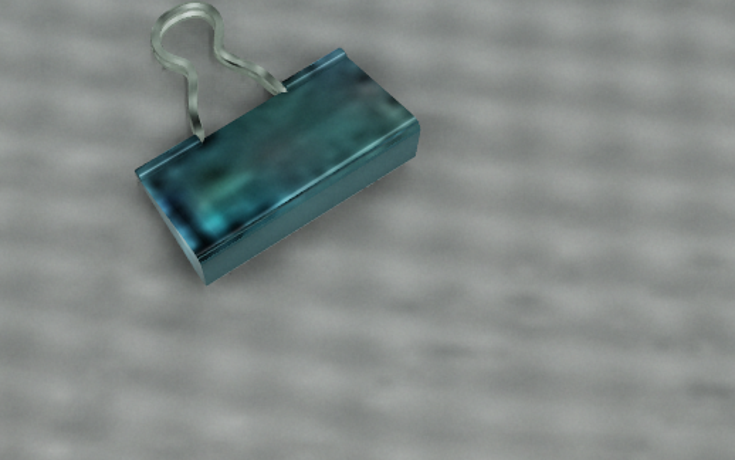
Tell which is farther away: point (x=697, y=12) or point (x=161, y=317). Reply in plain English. Point (x=697, y=12) is the more distant one.
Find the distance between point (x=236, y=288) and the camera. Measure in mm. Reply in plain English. Estimated at 145 mm.
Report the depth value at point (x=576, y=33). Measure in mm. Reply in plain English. Roughly 161 mm from the viewpoint.
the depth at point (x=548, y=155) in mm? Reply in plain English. Roughly 156 mm from the viewpoint.
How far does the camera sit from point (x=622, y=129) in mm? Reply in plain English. Looks like 158 mm.
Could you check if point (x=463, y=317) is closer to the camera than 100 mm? Nope.
